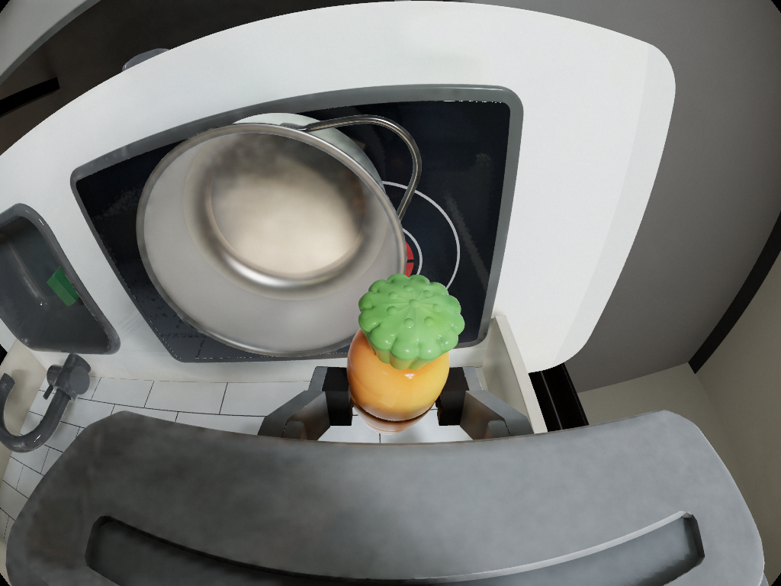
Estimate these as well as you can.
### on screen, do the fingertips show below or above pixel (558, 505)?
Above

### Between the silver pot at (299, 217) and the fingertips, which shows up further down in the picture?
The fingertips

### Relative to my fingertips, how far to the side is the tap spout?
Left: 36.2 cm

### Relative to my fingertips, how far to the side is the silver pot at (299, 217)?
Left: 5.1 cm

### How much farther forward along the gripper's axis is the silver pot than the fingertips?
6.6 cm

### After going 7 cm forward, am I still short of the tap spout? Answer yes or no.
No

